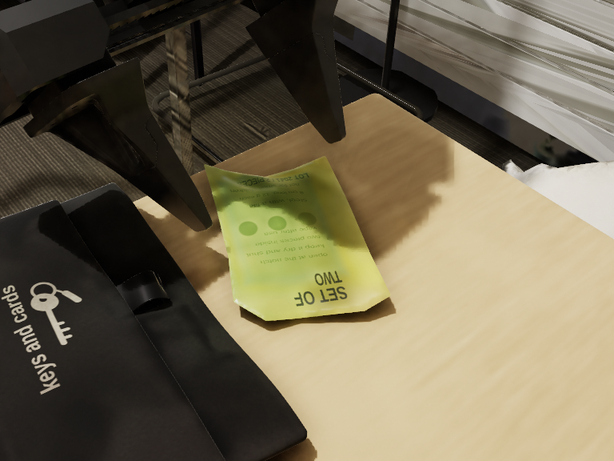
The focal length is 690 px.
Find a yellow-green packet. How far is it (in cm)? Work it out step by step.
Location: (321, 256)
Edges: (226, 250), (356, 221)
Apparent size = √((356 - 226)² + (250 - 221)²) = 133 px
Actual size ≈ 5.9 cm
Depth = focal length · actual size / apparent size = 690 · 5.9 / 133 = 30.6 cm
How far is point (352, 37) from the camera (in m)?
1.97
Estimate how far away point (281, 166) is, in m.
0.34
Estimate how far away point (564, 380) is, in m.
0.26
